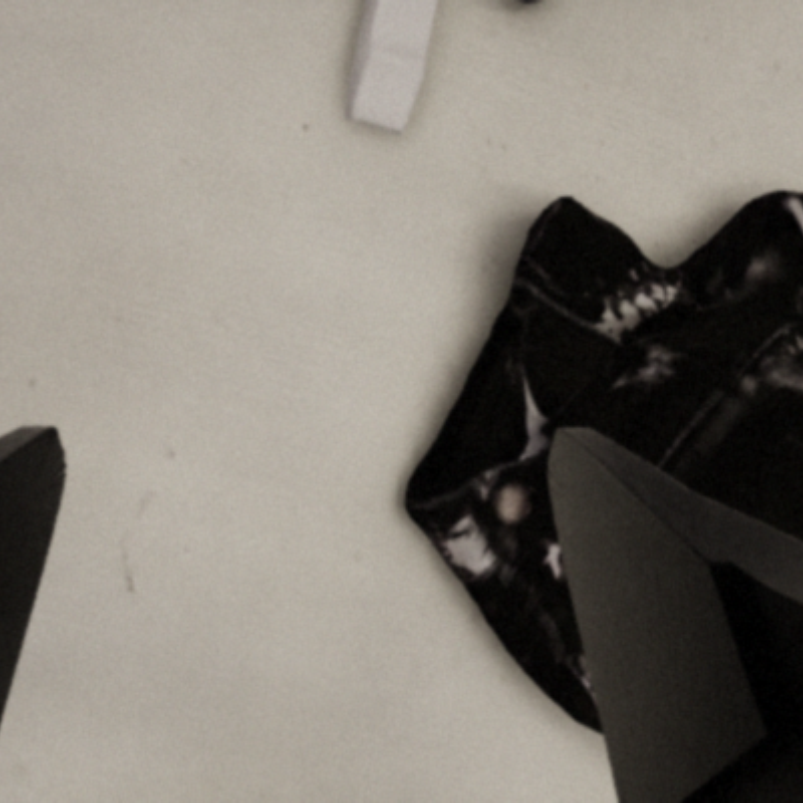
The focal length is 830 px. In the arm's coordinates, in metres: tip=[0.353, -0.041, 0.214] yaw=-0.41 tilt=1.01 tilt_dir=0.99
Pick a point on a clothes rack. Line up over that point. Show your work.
Clothes rack: pixel (376, 63)
Going straight down, the gripper lands at: (192, 425)
Offset right in the picture ~ 0.076 m
Offset up in the picture ~ 0.155 m
Picture right, in the arm's axes = (cos(yaw), sin(yaw)) = (cos(-0.41), sin(-0.41)) = (0.917, -0.399)
Picture up, in the arm's axes = (-sin(yaw), cos(yaw)) = (0.399, 0.917)
Move = offset right * picture right + offset up * picture up = 0.076 * (0.917, -0.399) + 0.155 * (0.399, 0.917) = (0.132, 0.112) m
Goal = tip + move = (0.353, -0.041) + (0.132, 0.112) = (0.485, 0.071) m
Length of the move = sqrt(0.132**2 + 0.112**2) = 0.173 m
Lined up already (within 0.02 m)? 0.173 >= 0.02, so no
